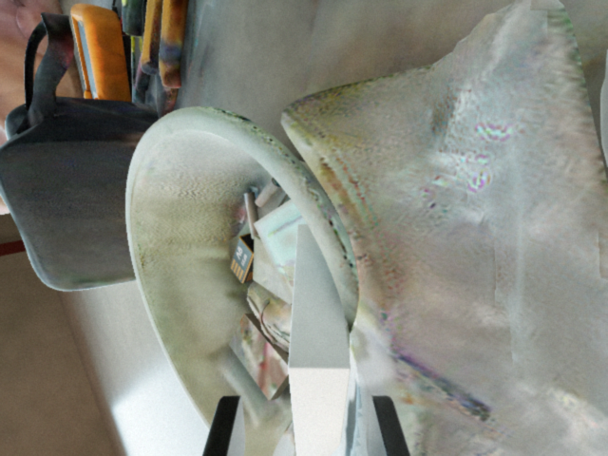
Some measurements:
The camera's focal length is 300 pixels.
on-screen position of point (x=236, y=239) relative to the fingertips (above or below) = above
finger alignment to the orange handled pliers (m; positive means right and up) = -0.158, 0.160
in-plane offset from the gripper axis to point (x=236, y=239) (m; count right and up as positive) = -0.074, -0.030
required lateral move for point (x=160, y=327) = left
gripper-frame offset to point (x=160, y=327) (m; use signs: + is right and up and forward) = -0.141, -0.101, 0.179
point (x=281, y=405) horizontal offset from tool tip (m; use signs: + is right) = -0.020
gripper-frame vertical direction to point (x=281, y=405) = down
